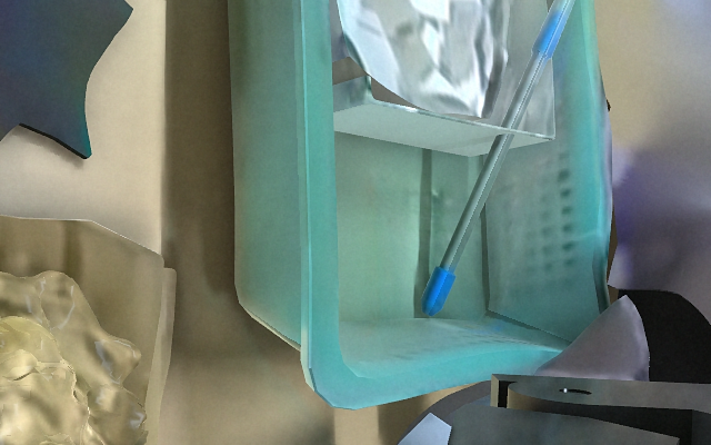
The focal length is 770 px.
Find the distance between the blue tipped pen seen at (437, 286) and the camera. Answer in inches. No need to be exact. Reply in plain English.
The camera sees the blue tipped pen seen at (437, 286) at a depth of 13 in.
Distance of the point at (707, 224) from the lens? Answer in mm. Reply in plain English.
In camera coordinates, the point at (707, 224) has a depth of 332 mm.
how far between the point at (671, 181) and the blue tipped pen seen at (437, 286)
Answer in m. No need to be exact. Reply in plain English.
In the real scene, the point at (671, 181) and the blue tipped pen seen at (437, 286) are separated by 0.17 m, point to point.
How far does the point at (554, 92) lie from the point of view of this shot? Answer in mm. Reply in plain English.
The distance from the camera to the point at (554, 92) is 355 mm.
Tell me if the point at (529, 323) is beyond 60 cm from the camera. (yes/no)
no
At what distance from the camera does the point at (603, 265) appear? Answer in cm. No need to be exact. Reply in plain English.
The depth of the point at (603, 265) is 34 cm.
